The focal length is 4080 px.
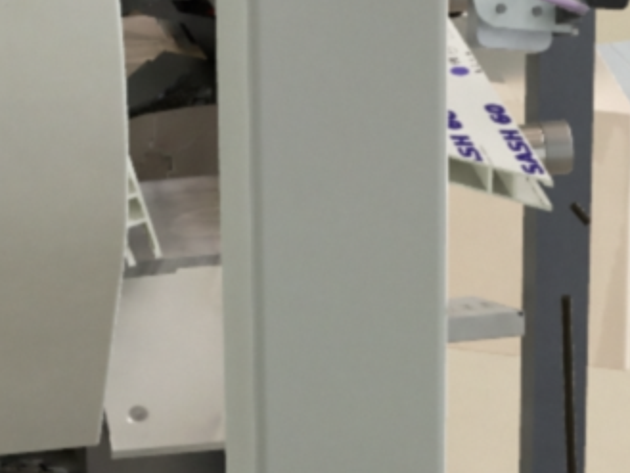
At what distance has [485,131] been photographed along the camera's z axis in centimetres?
247.7

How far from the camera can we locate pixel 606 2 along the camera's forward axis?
2.244m

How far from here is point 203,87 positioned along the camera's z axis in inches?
102.09

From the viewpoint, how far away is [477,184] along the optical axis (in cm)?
245.5

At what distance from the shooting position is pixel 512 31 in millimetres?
2181

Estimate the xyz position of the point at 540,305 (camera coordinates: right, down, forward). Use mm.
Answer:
(171, 52, 3087)

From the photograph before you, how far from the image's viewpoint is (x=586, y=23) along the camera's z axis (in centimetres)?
299.3

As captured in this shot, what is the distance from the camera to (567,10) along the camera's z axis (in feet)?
7.100

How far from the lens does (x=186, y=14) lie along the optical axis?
258.7 cm

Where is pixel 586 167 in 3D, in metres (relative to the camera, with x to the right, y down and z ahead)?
(0.203, -0.051, 3.044)

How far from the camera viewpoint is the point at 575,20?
2173 mm
